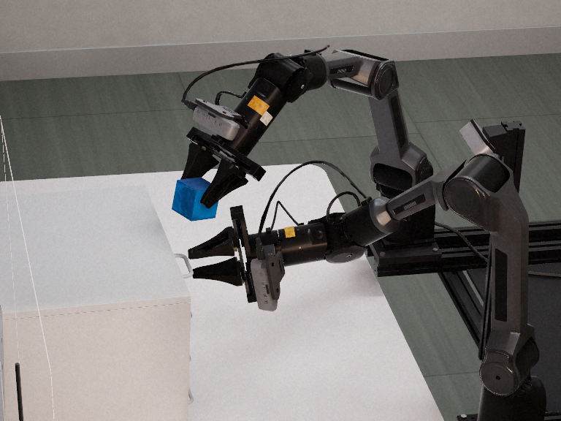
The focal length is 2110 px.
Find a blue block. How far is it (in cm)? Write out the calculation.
Pixel: (191, 196)
Edge pixels: (191, 178), (196, 220)
Size in pixels = sqrt((196 - 191)^2 + (220 - 178)^2) = 42 px
Physical size: about 6.7 cm
Distance = focal length * physical size / size in pixels = 2110 * 6.7 / 42 = 336.6 cm
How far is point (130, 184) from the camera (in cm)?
396.7
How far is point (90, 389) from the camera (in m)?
3.000
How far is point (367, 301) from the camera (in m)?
3.623
